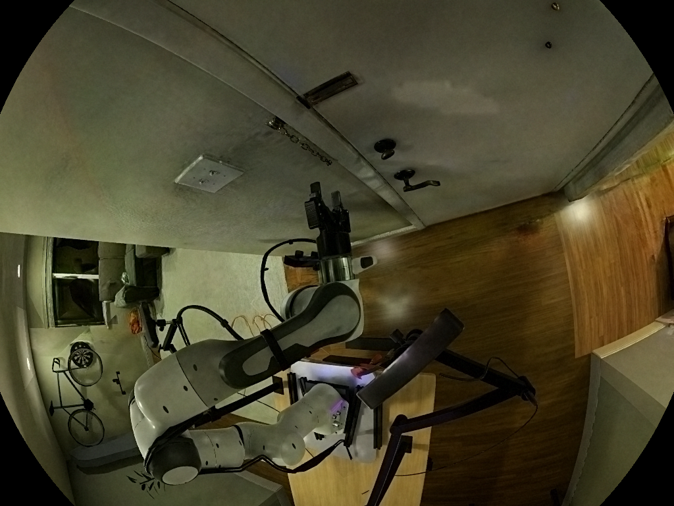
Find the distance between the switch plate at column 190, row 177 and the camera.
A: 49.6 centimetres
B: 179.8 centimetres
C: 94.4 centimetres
A: 49.6 centimetres

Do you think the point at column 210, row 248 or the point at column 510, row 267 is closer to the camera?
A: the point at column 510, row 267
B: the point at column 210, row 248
B: the point at column 210, row 248

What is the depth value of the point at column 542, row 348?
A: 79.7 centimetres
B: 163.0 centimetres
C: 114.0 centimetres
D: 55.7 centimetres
C: 114.0 centimetres

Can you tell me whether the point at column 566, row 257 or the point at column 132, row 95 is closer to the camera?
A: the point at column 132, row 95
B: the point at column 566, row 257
A: the point at column 132, row 95

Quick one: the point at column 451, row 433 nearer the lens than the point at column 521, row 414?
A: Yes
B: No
B: No

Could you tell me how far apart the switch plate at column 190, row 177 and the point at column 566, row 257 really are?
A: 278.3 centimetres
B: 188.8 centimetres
B: 188.8 centimetres

